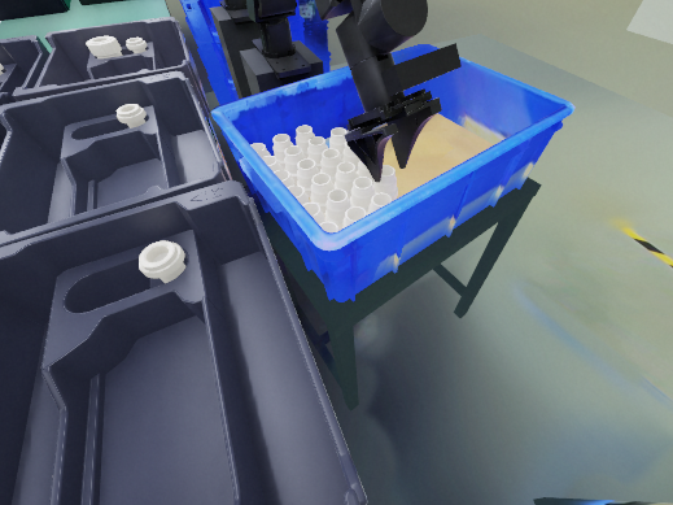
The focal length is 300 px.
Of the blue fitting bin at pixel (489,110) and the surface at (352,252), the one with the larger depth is the blue fitting bin at pixel (489,110).
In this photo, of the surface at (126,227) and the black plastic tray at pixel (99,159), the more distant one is the black plastic tray at pixel (99,159).
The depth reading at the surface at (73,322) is 9.4 in.
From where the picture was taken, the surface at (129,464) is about 8.8 in away.
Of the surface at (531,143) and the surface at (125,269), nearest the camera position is the surface at (125,269).
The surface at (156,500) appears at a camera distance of 8.3 in.
